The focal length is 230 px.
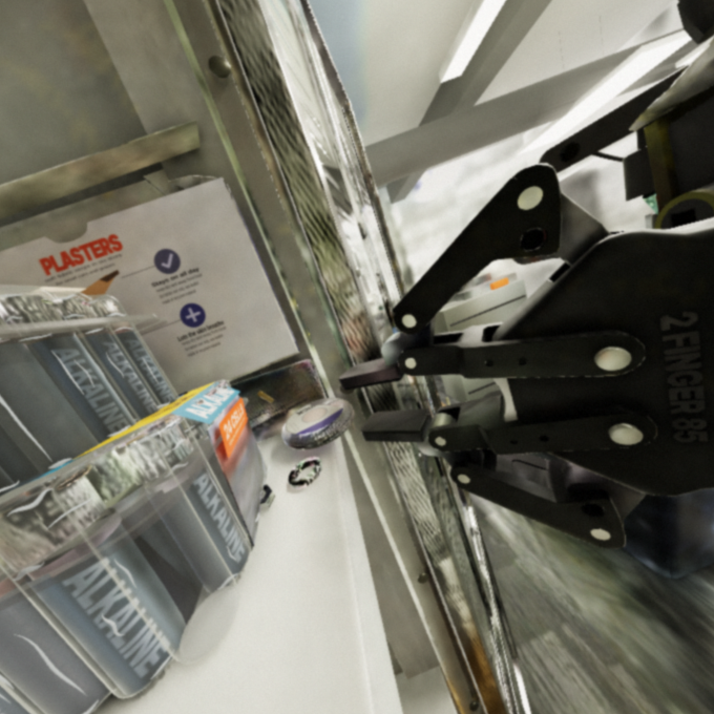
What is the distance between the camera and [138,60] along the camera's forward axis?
0.127 metres

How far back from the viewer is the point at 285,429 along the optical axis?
12.7cm

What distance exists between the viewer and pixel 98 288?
0.108 m

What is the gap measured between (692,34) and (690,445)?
0.151 metres

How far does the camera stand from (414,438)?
11.6 cm

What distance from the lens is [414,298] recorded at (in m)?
0.093

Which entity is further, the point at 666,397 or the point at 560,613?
the point at 560,613

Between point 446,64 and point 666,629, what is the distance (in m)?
2.549

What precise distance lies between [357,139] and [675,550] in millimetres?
1718

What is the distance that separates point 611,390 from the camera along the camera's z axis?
0.077 m

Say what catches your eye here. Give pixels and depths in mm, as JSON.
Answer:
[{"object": "small ring", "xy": [300, 483], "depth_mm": 93}, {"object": "wick spool", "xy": [331, 412], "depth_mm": 130}, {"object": "cabinet door", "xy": [292, 110], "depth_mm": 123}, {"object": "battery packs", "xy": [116, 595], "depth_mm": 41}]

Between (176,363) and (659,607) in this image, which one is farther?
(659,607)

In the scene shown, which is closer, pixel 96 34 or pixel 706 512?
pixel 96 34

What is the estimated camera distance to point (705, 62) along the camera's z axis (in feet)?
0.333

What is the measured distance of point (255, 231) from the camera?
0.493 ft

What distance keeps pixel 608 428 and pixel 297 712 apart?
0.103 metres

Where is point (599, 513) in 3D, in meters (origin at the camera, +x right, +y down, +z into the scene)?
(0.087, 0.059, 0.091)

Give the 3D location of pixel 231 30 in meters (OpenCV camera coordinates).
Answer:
(-0.065, -0.160, 0.119)
